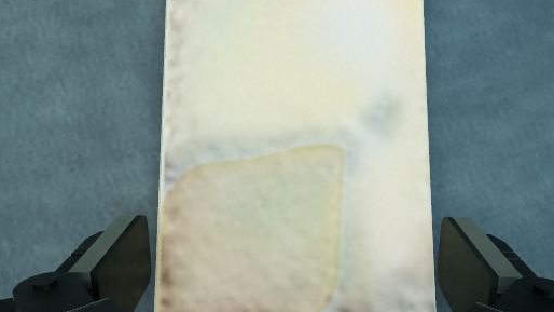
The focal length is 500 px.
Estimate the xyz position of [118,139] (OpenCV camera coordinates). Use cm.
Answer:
(-6.2, -0.6, 19.5)

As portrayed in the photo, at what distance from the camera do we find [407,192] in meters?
0.148

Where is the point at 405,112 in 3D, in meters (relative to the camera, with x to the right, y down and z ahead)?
(0.039, -0.013, 0.153)

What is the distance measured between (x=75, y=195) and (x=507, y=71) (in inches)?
6.85

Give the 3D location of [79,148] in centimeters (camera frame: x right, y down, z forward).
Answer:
(-7.7, -0.3, 19.5)

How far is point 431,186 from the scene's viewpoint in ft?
0.618

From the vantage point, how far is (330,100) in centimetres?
15.3

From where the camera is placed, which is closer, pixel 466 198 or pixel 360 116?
pixel 360 116

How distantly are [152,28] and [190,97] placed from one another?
0.064m

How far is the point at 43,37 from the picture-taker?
204mm

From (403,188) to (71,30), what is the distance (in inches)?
5.77

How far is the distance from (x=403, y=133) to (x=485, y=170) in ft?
0.184

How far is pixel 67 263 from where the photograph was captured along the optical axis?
12.1 cm

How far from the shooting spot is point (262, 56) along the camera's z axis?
0.514ft

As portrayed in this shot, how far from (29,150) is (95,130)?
27 millimetres

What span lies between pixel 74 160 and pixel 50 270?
0.042 m

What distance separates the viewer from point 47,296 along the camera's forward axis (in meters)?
0.098

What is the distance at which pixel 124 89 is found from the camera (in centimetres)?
19.9

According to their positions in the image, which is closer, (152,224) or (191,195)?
(191,195)

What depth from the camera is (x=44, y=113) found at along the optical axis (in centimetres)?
19.8
